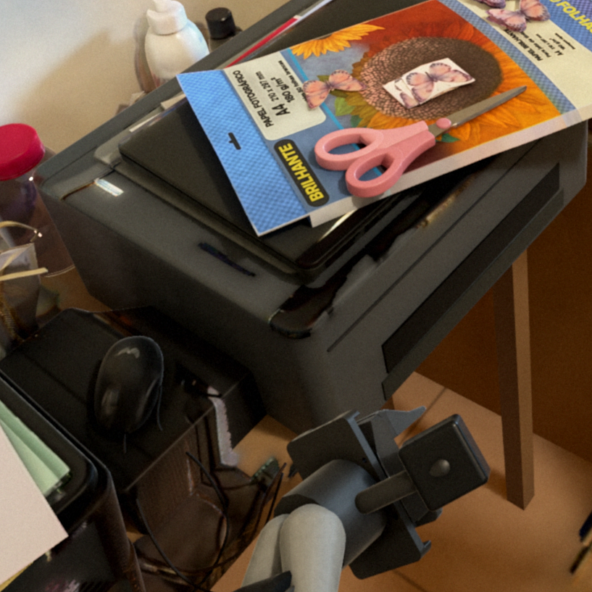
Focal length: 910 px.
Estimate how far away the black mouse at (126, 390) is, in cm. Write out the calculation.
Real size ≈ 8.3 cm
Opposite edges: (115, 435), (140, 336)
Size in pixels = √((140 − 115)² + (435 − 336)²) = 102 px
Distance = focal length × real size / size in pixels = 910 × 8.3 / 102 = 74.0 cm
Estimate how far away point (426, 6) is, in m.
0.907
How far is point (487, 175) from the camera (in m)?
0.793
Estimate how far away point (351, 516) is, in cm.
55.7
